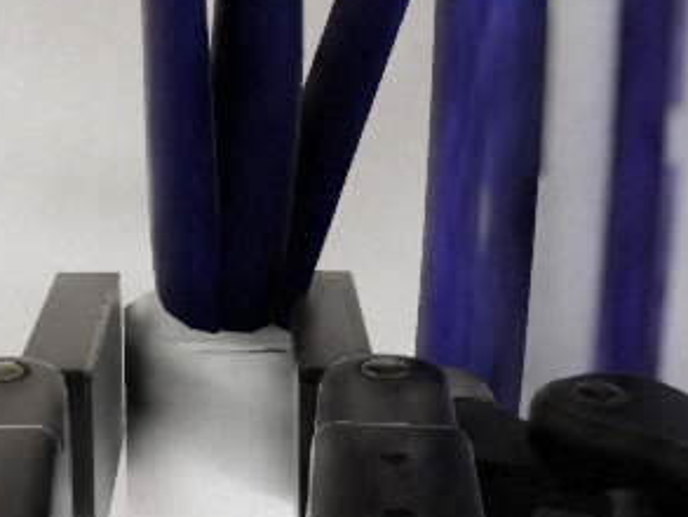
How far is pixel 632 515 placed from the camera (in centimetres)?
12.7

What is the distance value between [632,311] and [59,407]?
0.207 feet

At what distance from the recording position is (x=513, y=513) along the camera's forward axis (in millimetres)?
128

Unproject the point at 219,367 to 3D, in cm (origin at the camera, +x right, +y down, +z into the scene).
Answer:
(-1.4, 1.2, 15.8)

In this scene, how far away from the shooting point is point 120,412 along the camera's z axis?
6.91 inches

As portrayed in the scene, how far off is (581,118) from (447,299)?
1.29 inches

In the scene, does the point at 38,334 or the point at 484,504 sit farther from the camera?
the point at 38,334

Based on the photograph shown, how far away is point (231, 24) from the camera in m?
0.163

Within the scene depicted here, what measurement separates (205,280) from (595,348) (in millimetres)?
44

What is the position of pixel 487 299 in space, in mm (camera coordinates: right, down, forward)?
(16, 5, 165)

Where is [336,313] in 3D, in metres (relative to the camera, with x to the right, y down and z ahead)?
(-0.001, 0.006, 0.159)

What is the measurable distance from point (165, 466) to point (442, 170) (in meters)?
0.049

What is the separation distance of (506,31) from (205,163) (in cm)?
3.6

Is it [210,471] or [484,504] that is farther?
[210,471]

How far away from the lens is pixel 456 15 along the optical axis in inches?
6.66

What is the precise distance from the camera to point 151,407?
0.164 m

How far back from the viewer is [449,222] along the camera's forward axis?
0.570 ft

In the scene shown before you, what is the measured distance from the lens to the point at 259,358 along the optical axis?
15.8cm

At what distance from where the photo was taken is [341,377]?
132 millimetres
